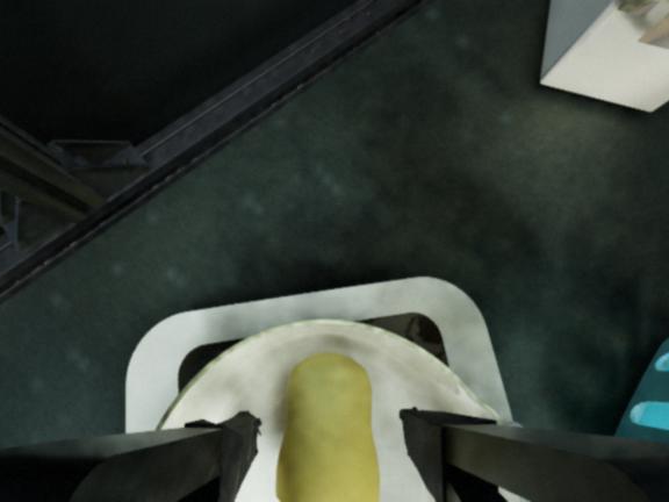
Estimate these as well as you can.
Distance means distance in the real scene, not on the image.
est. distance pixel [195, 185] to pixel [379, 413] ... 16 centimeters
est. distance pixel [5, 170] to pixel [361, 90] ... 19 centimeters
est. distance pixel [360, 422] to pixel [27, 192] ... 16 centimeters
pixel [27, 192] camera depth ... 12 centimeters
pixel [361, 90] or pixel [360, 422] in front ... pixel [360, 422]
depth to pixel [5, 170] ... 12 centimeters
